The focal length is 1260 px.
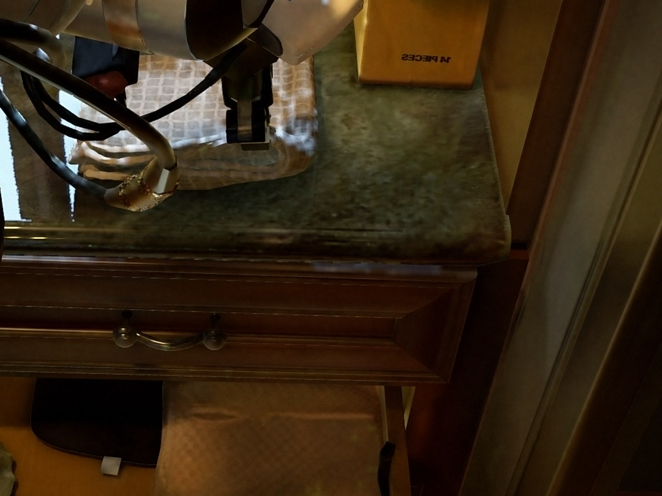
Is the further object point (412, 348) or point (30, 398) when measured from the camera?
point (30, 398)

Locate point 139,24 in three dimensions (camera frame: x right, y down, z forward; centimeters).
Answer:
(-9.9, -11.6, 64.8)

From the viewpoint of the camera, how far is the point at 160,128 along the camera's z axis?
104.3cm

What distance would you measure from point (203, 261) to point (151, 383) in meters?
0.265

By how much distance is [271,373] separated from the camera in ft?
3.778

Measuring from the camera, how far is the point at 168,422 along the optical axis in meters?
1.209

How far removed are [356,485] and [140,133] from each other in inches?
33.70

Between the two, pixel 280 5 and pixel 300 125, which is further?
pixel 300 125

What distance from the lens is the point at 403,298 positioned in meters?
1.078

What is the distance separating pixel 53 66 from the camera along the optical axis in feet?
1.079

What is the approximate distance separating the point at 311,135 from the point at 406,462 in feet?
1.107

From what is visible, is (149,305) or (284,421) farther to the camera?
(284,421)

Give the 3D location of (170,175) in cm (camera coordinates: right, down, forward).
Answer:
(-5.4, -2.4, 42.0)

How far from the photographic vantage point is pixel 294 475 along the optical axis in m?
1.177

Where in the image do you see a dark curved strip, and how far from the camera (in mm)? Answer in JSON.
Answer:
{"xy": [383, 460], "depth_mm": 1166}

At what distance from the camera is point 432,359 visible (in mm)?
1144

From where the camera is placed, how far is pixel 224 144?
37.74 inches

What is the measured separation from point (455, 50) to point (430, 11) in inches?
1.89
